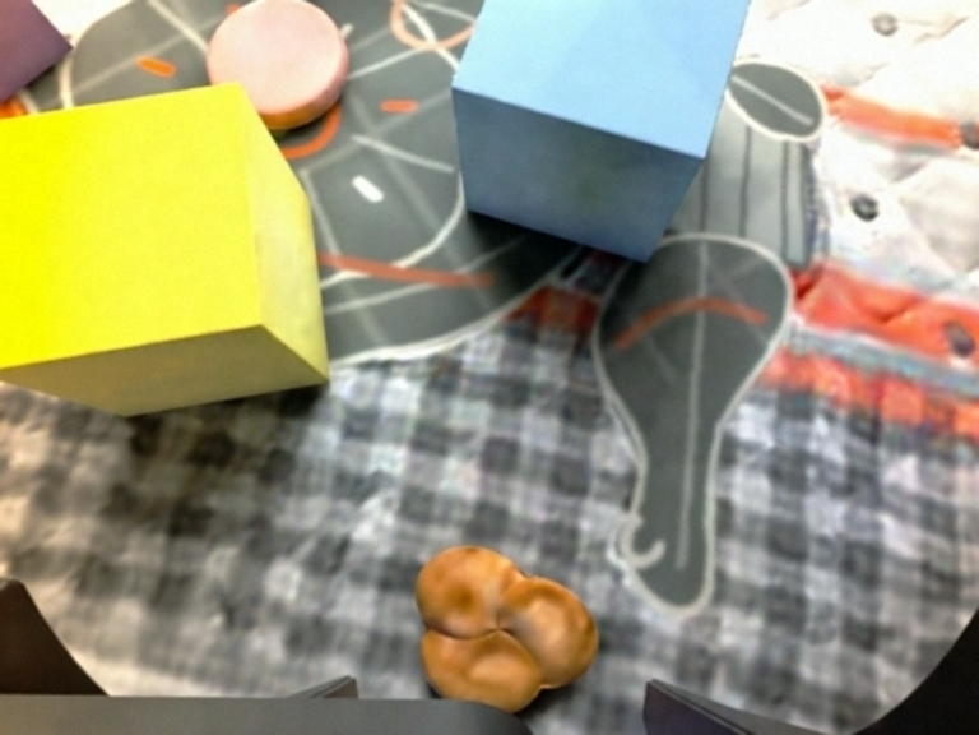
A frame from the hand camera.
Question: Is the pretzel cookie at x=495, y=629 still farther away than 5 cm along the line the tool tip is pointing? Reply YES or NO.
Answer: NO

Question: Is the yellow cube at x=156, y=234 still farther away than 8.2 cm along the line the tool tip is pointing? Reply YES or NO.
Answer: NO

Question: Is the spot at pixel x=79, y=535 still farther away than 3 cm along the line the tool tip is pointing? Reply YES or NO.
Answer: YES

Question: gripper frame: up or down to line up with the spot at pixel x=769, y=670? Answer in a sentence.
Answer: In gripper coordinates, the vertical direction toward the spot at pixel x=769, y=670 is down.

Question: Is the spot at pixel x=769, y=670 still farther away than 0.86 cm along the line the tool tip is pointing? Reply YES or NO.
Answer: YES

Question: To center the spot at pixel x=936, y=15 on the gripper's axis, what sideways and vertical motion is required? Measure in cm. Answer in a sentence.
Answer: In the gripper's frame, pointing the fingers straight at the spot at pixel x=936, y=15 calls for a shift of 14.5 cm right and 14.9 cm up.

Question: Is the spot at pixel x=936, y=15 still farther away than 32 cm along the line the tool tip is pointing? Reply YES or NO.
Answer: NO

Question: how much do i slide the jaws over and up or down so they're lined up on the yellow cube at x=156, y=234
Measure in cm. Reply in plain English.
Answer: Needs 7.6 cm left and 9.8 cm up to point at the yellow cube at x=156, y=234.

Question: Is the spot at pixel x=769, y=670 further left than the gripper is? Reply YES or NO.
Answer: NO

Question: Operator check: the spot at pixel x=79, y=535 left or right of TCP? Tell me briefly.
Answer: Easy: left.

